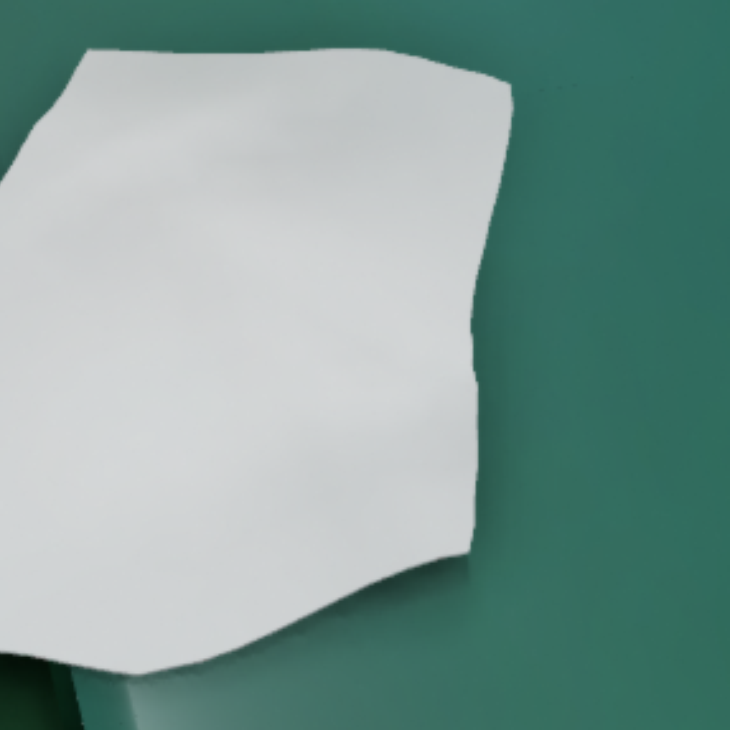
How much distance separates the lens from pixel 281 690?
0.539 m

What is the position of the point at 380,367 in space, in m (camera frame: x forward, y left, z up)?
(0.554, -0.002, 0.000)

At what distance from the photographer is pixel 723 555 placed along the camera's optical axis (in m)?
0.554

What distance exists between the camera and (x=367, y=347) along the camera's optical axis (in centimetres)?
55.6

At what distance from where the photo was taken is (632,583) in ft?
1.807

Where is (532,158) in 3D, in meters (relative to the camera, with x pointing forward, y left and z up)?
(0.581, -0.020, 0.025)

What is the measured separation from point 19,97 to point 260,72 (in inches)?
1.14

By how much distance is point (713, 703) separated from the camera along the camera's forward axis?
543 mm

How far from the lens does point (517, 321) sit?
0.568 meters

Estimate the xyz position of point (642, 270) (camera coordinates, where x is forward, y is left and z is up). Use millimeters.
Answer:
(574, -33, 11)

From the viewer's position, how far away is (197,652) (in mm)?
538

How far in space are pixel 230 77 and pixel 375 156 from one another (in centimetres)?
2.0

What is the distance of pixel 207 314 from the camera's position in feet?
1.832

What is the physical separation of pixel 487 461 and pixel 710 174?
5.0 cm

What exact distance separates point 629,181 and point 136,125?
0.197ft

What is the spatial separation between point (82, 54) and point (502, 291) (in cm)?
5.9

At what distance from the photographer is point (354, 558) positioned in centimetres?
54.4
